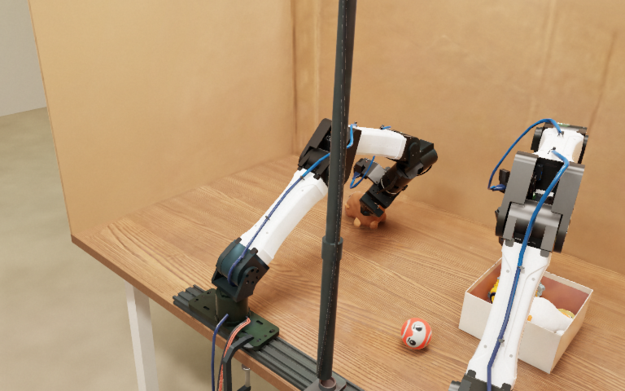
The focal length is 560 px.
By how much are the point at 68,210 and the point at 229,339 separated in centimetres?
60.3

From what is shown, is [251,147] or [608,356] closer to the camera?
[608,356]

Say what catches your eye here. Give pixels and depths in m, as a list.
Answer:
- red ball [415, 335]: 1.052 m

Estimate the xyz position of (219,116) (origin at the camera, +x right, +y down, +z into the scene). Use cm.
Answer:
(-27.7, -23.6, 166.1)

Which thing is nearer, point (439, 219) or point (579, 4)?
point (579, 4)

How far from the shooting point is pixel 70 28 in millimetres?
1247

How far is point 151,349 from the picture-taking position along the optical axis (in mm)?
1636

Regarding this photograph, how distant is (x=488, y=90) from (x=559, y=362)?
678 millimetres

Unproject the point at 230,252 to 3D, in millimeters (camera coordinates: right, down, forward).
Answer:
(-155, 107, 1062)

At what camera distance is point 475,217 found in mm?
1555

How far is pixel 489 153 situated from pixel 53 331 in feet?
5.84

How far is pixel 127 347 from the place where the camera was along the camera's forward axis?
2140 millimetres

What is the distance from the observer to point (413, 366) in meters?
1.04

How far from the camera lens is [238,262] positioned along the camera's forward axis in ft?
3.39

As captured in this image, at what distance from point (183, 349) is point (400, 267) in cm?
115.1

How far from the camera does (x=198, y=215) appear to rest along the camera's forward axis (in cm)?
152.7

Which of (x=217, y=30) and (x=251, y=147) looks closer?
(x=217, y=30)

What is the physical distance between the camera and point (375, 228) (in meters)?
1.49
